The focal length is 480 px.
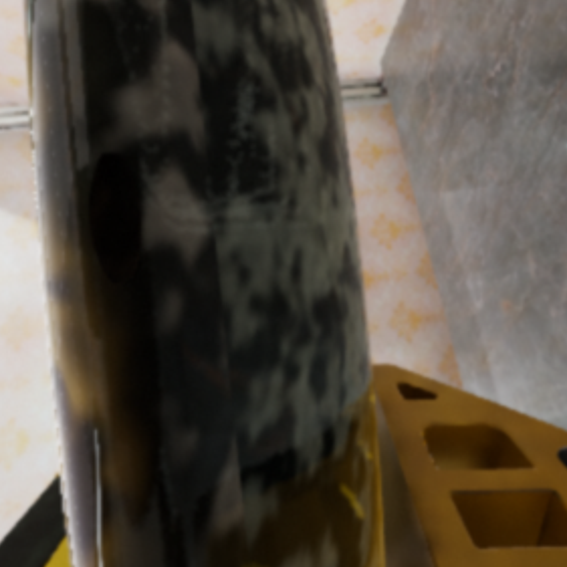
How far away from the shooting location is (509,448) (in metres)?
0.067

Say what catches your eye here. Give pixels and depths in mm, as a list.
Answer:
- large brown patterned plate [227, 281]: 21 mm

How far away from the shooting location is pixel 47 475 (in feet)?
2.337

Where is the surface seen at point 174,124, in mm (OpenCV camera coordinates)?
(-4, -7, 18)

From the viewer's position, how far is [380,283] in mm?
766

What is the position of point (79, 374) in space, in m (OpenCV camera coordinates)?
(-0.007, 0.002, 0.018)

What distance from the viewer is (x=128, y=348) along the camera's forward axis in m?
0.018

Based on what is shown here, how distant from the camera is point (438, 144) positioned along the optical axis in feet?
1.905

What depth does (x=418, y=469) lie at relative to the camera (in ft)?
0.203

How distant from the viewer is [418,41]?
572mm

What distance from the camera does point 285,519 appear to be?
0.087ft

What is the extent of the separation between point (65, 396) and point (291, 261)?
1.2cm
